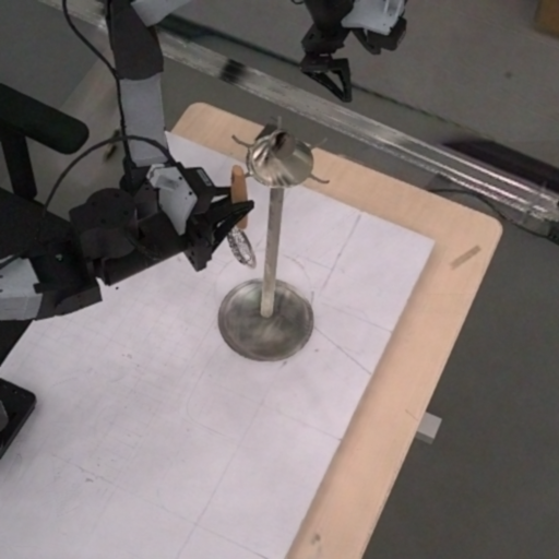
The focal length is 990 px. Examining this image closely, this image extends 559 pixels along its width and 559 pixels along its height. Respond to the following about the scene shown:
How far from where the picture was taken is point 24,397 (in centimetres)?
142.5

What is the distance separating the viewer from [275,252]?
53.87 inches

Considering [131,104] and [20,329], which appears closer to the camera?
[131,104]

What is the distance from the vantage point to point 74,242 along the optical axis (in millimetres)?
1143

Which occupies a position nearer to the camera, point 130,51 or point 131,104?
point 130,51

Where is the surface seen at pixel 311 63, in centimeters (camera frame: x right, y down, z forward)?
(4.3, -28.5, 131.2)

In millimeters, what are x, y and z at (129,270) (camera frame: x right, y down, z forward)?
(-176, -11, 1164)

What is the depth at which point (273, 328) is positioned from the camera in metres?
1.510

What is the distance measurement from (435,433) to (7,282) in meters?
1.218

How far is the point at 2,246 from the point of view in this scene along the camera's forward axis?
183.2 cm

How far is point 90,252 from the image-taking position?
111.6 centimetres

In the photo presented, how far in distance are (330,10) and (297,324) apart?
48.2 cm

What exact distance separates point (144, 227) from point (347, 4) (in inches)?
15.99

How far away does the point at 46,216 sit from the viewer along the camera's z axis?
6.156 feet

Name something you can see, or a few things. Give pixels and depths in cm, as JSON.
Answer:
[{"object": "round metal mesh strainer", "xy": [238, 256], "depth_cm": 132.1}, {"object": "silver metal stand", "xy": [274, 331], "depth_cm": 150.8}]

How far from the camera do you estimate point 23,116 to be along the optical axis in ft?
5.718

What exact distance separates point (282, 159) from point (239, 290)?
399mm

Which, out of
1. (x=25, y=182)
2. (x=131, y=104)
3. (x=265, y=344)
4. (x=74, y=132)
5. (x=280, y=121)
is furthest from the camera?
(x=25, y=182)
